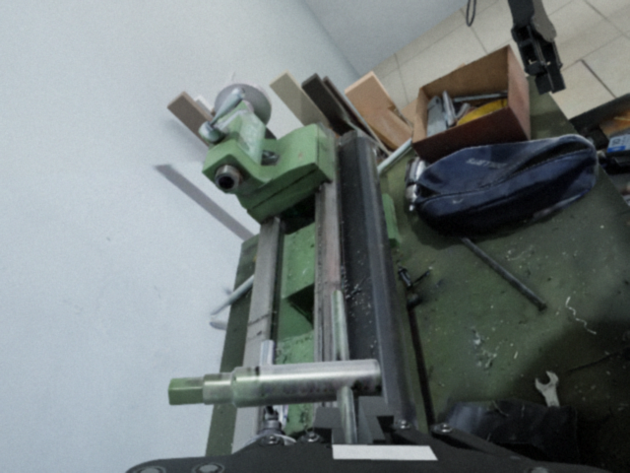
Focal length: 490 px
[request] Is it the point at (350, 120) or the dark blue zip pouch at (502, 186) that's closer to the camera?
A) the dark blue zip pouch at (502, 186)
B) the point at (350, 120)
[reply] A) the dark blue zip pouch at (502, 186)
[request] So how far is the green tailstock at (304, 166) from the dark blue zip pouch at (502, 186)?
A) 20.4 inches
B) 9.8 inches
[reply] B) 9.8 inches
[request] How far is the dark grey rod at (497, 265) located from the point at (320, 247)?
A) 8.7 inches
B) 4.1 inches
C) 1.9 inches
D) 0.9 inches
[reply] A) 8.7 inches
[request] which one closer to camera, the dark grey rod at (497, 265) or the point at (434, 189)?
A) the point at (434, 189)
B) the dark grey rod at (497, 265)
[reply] B) the dark grey rod at (497, 265)
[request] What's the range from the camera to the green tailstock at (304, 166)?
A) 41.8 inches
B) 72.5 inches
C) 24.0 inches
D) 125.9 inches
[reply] C) 24.0 inches
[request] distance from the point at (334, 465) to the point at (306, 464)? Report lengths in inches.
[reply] 0.2 inches
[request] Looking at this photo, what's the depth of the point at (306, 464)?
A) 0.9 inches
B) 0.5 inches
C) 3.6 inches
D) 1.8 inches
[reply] C) 3.6 inches
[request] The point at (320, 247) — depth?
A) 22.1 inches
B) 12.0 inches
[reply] A) 22.1 inches
